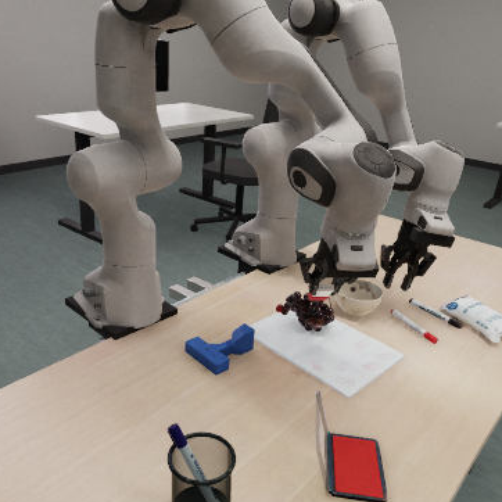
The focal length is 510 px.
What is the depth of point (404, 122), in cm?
119.8
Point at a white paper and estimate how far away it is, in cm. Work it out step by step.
Position in the image: (334, 344)
Edge pixels: (267, 317), (377, 377)
Size in the image = √((377 − 267)² + (377 − 317)²) = 125 px
Real size ≈ 28.6 cm
Distance from the camera = focal length × real size / size in the image = 510 × 28.6 / 125 = 116.7 cm
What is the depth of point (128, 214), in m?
0.997
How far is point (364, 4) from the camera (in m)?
1.079
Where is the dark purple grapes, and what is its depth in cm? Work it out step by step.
Position in the image: (304, 312)
Edge pixels: (288, 296), (328, 323)
Size in the image = √((328 − 288)² + (323 − 296)²) = 48 px
Real size ≈ 10.7 cm
Distance from the camera = focal length × real size / size in the image = 510 × 10.7 / 48 = 113.7 cm
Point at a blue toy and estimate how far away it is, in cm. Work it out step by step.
Position in the image: (215, 362)
Edge pixels: (195, 359), (253, 342)
Size in the image = √((253 − 195)² + (359 − 342)²) = 60 px
Real size ≈ 12.7 cm
Distance from the camera = focal length × real size / size in the image = 510 × 12.7 / 60 = 108.0 cm
